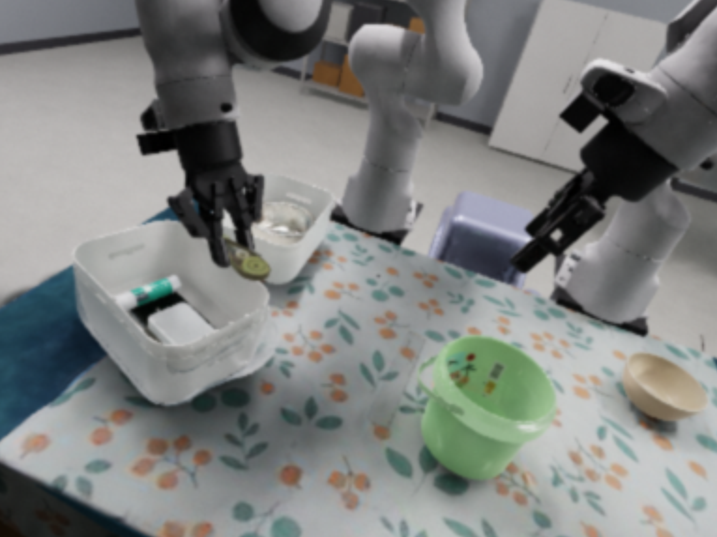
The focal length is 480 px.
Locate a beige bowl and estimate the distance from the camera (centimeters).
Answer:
(663,386), 80.5 centimeters

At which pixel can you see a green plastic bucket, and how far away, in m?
(515,403), 0.646 m

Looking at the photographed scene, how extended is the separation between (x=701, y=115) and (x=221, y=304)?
597 millimetres

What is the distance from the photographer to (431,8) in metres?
0.784

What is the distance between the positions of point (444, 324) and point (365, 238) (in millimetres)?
276

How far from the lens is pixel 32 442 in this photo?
0.508 metres

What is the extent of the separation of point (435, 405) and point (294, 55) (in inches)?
17.08

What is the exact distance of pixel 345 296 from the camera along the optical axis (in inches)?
32.96

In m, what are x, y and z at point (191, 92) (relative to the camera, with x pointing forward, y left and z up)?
(0.503, 0.181, 0.191)

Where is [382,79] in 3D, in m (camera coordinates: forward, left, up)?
(0.873, -0.043, 0.350)

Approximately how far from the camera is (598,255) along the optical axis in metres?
0.933

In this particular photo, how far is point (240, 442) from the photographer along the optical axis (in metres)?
0.565

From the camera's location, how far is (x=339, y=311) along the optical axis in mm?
801

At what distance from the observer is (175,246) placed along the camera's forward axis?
0.722 meters

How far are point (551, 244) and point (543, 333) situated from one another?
469 millimetres

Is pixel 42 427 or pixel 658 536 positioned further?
pixel 658 536

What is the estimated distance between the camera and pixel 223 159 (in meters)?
0.540

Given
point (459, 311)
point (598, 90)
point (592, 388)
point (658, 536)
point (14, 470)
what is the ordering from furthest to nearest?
point (459, 311)
point (592, 388)
point (658, 536)
point (14, 470)
point (598, 90)

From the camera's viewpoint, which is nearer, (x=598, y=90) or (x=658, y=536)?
(x=598, y=90)
